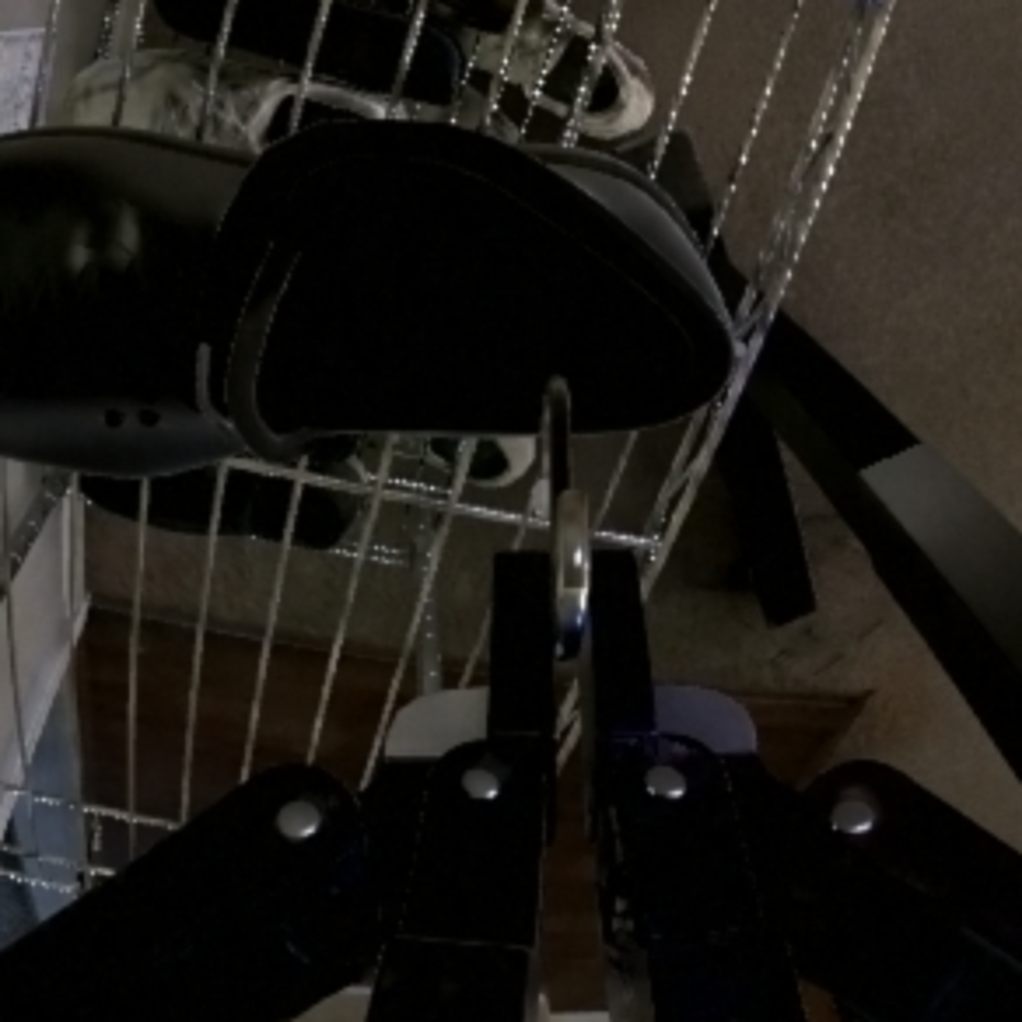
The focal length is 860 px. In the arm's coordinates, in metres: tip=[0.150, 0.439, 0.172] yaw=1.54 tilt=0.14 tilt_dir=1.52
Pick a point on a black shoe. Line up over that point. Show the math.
Black shoe: at (425, 306)
Going straight down, the gripper lands at: (475, 291)
Error right in the image ≈ -0.016 m
Error up in the image ≈ -0.003 m
Image right, in the arm's axes = (cos(yaw), sin(yaw)) = (cos(1.54), sin(1.54)) = (0.031, 1.000)
Image up, in the arm's axes = (-sin(yaw), cos(yaw)) = (-1.000, 0.031)
Move = error right * image right + error up * image up = -0.016 * (0.031, 1.000) + (-0.003) * (-1.000, 0.031) = (0.003, -0.016) m
Target = tip + move = (0.150, 0.439) + (0.003, -0.016) = (0.153, 0.423) m
Length of the move = sqrt(0.003^2 + (-0.016)^2) = 0.016 m
Lined up before moving (within 0.02 m)? 0.016 < 0.02, so yes
